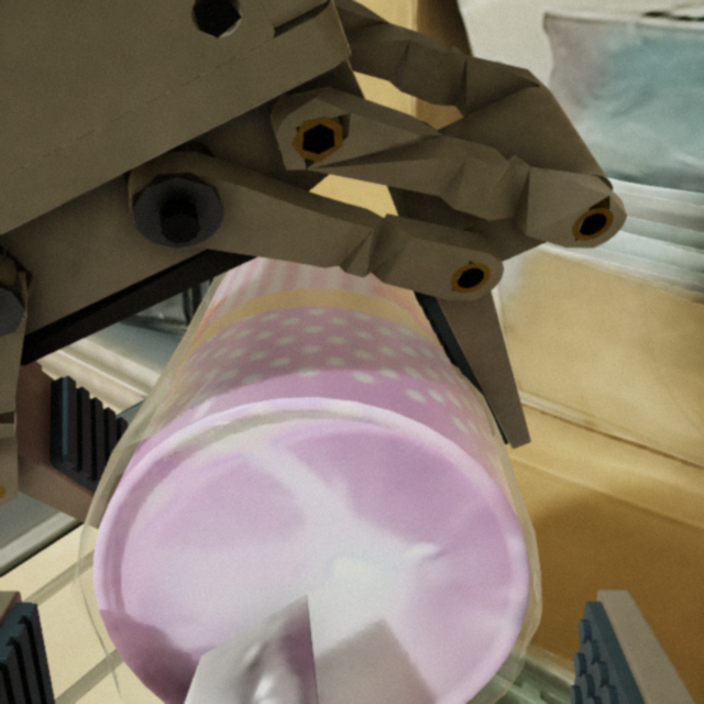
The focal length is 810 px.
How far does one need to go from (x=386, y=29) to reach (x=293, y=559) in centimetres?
8.1

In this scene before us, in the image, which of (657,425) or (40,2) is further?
(657,425)

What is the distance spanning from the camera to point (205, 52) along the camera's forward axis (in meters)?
0.076

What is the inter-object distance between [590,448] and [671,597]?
0.119 metres

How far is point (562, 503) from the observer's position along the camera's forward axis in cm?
44.3

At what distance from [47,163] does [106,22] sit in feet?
0.055

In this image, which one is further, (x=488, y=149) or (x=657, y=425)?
(x=657, y=425)

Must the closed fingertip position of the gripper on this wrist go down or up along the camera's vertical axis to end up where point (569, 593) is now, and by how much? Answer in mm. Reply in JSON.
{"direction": "down", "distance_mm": 77}

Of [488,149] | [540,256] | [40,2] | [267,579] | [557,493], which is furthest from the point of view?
[557,493]

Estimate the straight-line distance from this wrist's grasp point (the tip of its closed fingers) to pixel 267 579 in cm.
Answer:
0.8

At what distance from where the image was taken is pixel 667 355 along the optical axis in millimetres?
411

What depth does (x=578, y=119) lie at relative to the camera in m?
0.415

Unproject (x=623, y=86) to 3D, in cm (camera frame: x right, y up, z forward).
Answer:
(12.9, 12.6, 38.4)

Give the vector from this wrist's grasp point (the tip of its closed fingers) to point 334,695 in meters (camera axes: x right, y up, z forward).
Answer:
(0.003, -0.020, 0.008)

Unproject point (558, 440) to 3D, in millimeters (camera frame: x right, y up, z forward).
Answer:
(126, -54, 493)

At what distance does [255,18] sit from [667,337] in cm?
36.7

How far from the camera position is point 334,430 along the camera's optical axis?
0.118 metres

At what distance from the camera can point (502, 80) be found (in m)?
0.125

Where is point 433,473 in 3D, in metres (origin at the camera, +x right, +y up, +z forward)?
(0.012, -0.018, 0.121)

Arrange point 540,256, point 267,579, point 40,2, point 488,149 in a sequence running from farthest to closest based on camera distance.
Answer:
point 540,256
point 267,579
point 488,149
point 40,2

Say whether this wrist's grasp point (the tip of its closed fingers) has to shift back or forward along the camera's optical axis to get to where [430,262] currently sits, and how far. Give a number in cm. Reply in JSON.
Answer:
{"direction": "back", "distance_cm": 1.9}

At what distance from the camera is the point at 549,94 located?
4.94 inches

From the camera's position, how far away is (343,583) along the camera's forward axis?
129mm

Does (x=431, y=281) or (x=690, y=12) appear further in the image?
(x=690, y=12)

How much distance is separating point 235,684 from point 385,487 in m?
0.035

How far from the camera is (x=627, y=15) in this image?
34.7 centimetres
